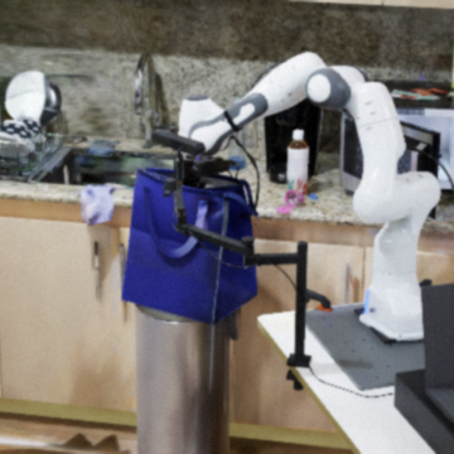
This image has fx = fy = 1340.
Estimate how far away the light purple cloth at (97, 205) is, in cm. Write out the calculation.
True size ≈ 10.0 cm
Edge pixels: (80, 204), (113, 206)
Apparent size = √((113 - 80)² + (206 - 204)²) = 33 px
Depth = focal length × true size / apparent size = 1340 × 10.0 / 33 = 406.1 cm
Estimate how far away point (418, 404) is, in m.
2.984
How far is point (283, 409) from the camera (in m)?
4.328
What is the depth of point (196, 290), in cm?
378.1
